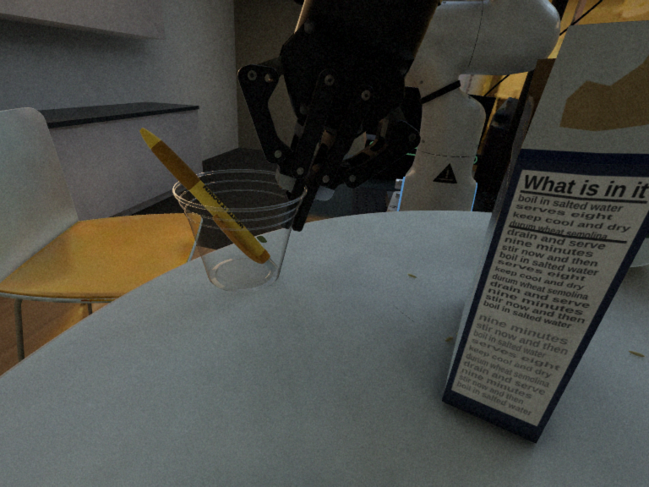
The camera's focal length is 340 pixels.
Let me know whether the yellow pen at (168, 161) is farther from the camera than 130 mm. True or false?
True
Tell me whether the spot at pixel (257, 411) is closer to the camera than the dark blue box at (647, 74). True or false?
False
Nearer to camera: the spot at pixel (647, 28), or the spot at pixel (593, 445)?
spot at pixel (647, 28)
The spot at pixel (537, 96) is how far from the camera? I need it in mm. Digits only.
204
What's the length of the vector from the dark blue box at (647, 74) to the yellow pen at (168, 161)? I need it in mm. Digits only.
226
